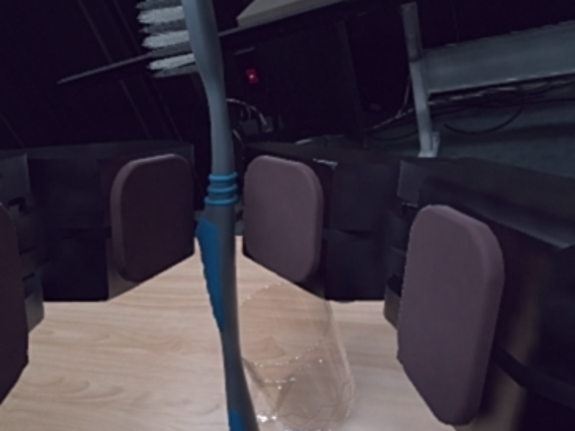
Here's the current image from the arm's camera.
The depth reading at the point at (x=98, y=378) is 462mm.
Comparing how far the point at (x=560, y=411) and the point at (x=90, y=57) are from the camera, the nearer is the point at (x=560, y=411).
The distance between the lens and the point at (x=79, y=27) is 1578mm.
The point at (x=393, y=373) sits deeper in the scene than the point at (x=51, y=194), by 281mm.
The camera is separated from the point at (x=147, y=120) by 1720mm.
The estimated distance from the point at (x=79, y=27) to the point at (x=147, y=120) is 391mm.
